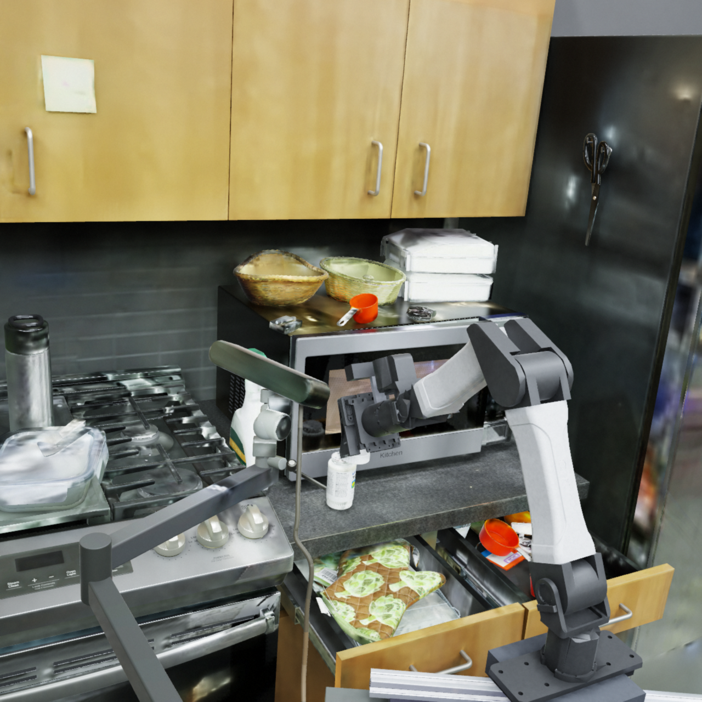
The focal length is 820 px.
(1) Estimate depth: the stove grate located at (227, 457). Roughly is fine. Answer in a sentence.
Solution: The depth is 5 ft.
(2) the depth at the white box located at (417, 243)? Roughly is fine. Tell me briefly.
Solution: 6 ft or so.
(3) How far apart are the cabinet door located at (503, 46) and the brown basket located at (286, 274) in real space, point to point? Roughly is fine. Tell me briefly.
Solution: Around 2 ft.
